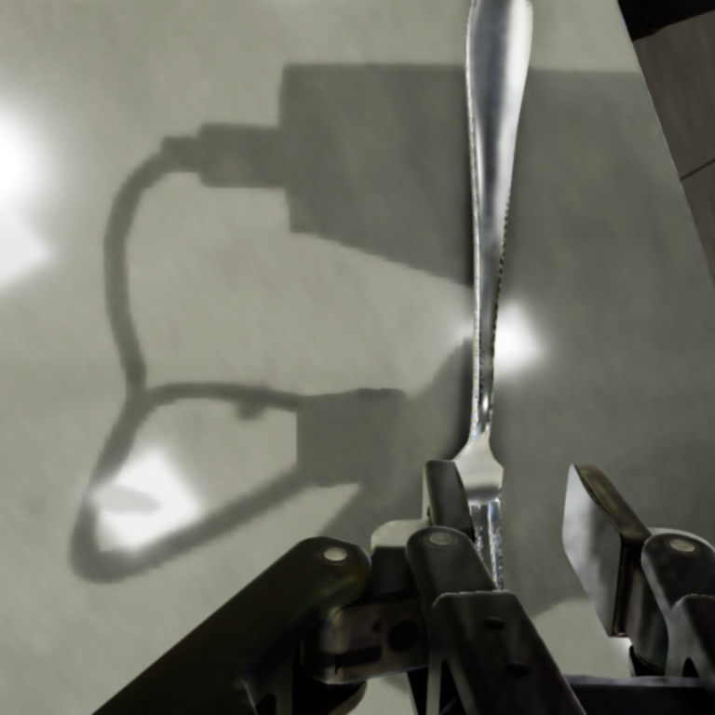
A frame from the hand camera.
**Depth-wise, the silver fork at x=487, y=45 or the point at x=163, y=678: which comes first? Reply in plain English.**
Looking at the silver fork at x=487, y=45 and the point at x=163, y=678, what sits nearer the lens is the point at x=163, y=678.

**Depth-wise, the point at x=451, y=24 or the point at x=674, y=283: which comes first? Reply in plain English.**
Looking at the point at x=451, y=24 and the point at x=674, y=283, what sits nearer the lens is the point at x=451, y=24.

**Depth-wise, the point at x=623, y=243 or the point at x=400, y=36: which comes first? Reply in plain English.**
Looking at the point at x=623, y=243 and the point at x=400, y=36, what sits nearer the lens is the point at x=400, y=36.

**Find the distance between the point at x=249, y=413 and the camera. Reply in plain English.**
In camera coordinates, the point at x=249, y=413 has a depth of 8.5 inches.

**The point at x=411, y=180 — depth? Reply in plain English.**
Measured from the camera, the point at x=411, y=180 is 8.2 inches away.

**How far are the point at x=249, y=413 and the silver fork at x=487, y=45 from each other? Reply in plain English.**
The point at x=249, y=413 and the silver fork at x=487, y=45 are 5.1 inches apart.

